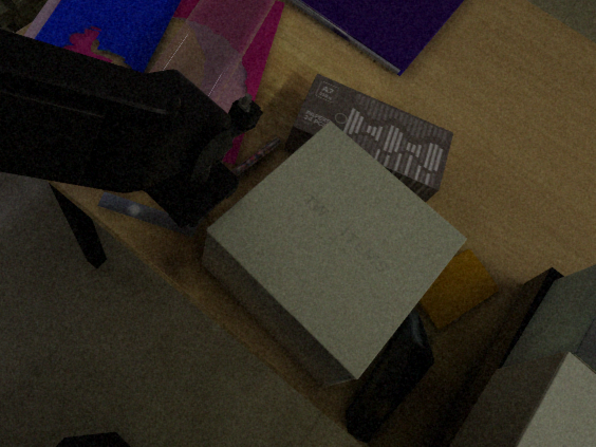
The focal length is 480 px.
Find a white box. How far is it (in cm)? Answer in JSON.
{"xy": [326, 262], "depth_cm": 46.0}
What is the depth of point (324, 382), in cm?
49.4
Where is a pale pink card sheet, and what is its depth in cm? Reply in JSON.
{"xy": [38, 23], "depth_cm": 65.5}
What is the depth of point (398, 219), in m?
0.49
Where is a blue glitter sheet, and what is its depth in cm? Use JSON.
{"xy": [145, 14], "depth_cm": 68.9}
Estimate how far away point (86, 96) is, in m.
0.29
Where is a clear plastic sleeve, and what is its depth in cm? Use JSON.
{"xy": [231, 31], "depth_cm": 63.2}
